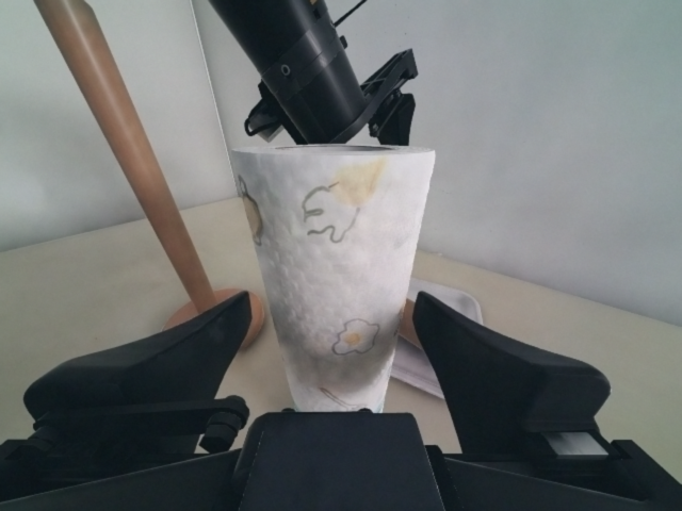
end effector to the wooden paper towel holder located at (74, 26) axial: 6.9 cm
sideways offset of the wooden paper towel holder located at (74, 26) from fingertips: left: 16.4 cm
left/right shift for the spot at (321, 116): left: 0.9 cm
the spot at (308, 69) offset from gripper (L/R): left: 1.5 cm
Euclidean distance to the spot at (459, 55) from fingertips: 44.8 cm
the spot at (308, 69) distance along gripper axis: 5.0 cm
measured depth of the spot at (321, 116): 14.0 cm
Up/down to aim the fingers at the spot at (308, 69) (camera frame): up
